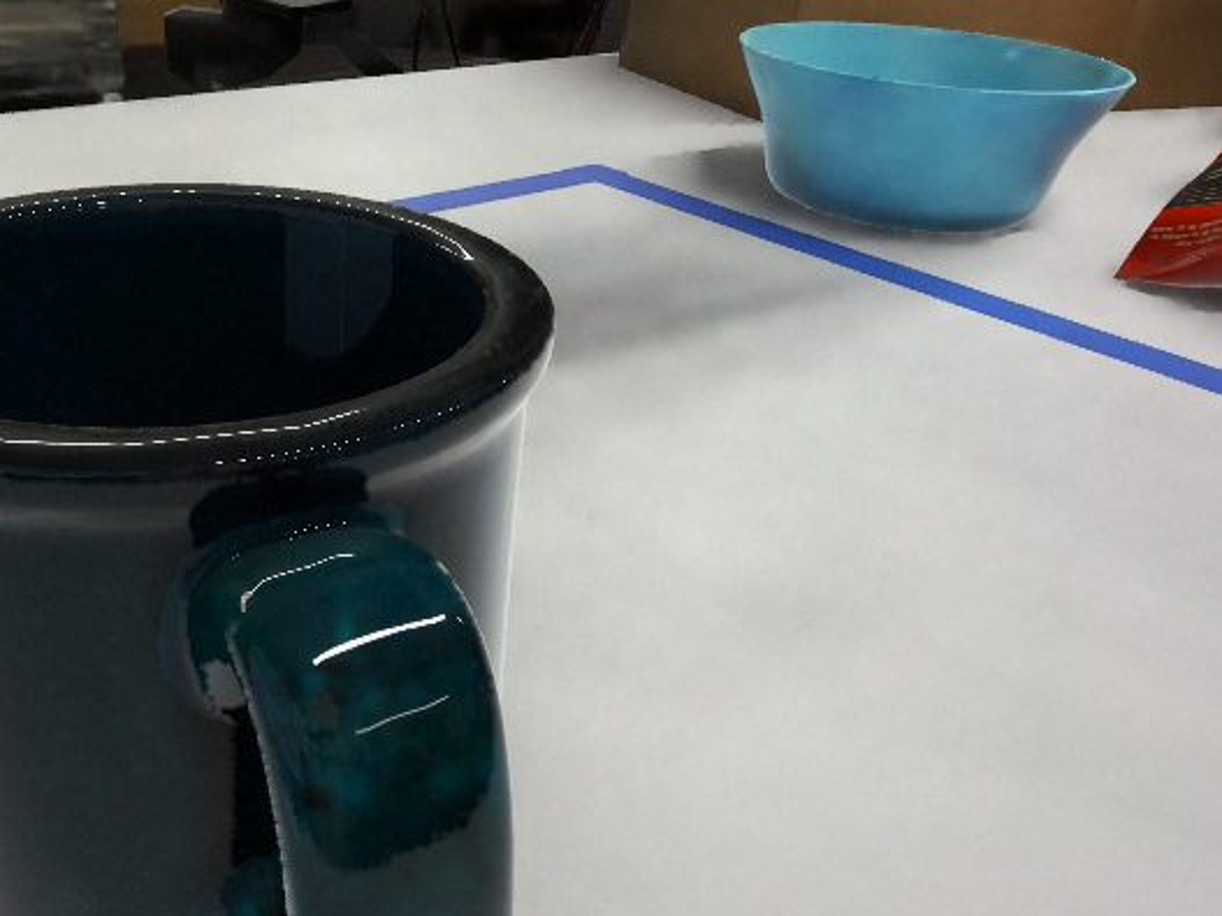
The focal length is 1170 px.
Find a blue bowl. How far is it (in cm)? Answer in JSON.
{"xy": [879, 110], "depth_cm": 48.9}
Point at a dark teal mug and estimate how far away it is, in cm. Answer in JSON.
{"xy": [175, 641], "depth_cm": 13.0}
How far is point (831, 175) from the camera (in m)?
0.525
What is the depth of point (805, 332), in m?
0.411
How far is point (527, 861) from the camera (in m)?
0.194
